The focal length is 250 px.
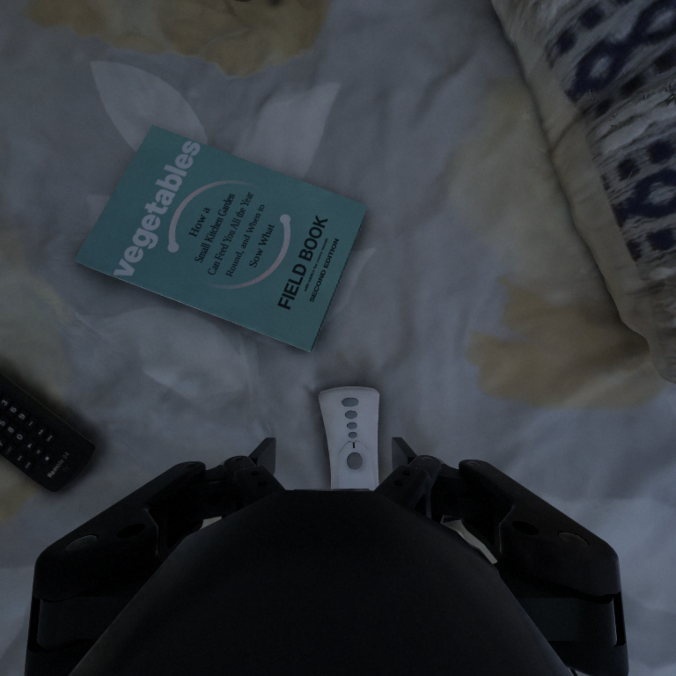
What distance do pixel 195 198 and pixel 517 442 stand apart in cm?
40.8

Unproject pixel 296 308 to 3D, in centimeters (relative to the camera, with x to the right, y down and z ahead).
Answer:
(-4.0, -2.8, 23.9)

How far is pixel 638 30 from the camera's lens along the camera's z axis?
22.0 centimetres

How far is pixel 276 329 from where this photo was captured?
236 mm

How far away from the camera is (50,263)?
0.246 metres

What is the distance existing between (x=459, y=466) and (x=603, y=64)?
385mm

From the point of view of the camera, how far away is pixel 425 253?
0.889 ft

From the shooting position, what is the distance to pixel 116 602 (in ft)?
0.191

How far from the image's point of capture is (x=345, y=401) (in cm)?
23.5

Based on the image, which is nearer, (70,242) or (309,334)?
(309,334)

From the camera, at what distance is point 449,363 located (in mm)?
266

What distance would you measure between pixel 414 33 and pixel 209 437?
51.0 centimetres

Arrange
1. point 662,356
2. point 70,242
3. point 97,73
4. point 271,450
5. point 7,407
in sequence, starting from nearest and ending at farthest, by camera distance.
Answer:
1. point 271,450
2. point 662,356
3. point 7,407
4. point 70,242
5. point 97,73

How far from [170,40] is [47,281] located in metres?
0.309

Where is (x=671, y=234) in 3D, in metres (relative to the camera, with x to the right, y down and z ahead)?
(0.273, -0.085, 0.205)

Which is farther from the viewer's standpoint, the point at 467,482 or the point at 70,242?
the point at 70,242

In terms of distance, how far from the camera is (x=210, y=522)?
0.246m

